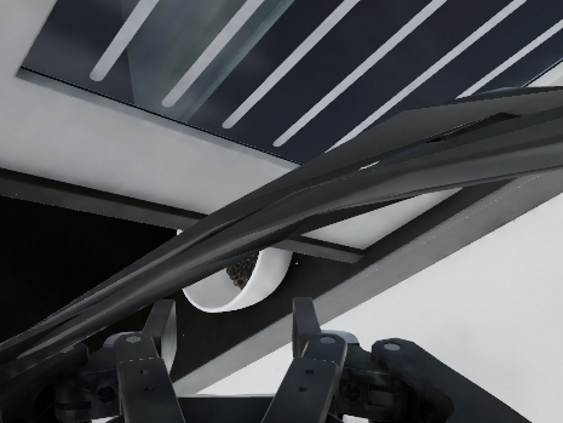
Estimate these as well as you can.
- Which one is more distant from the lens: the point at (443, 349) or the point at (217, 241)?
= point at (443, 349)
- Looking from the camera, how much further away is the point at (444, 215) than the point at (76, 417)? I need it in cm.
= 19.3
- Please identify which of the point at (385, 280) and the point at (510, 116) is nearest the camera.
= point at (510, 116)
- Estimate how far the point at (385, 280) lies from the point at (444, 215) in the physical scene. I need it in cm.
= 10.8
- Next, the distance between the point at (510, 116) and the point at (76, 417). I need it in cm.
= 14.0
- Report the depth value at the point at (248, 240). I need it in cm.
= 7.8
- Estimate the real-world distance between the point at (443, 349) and the point at (248, 240). I need it in cm.
= 37.0
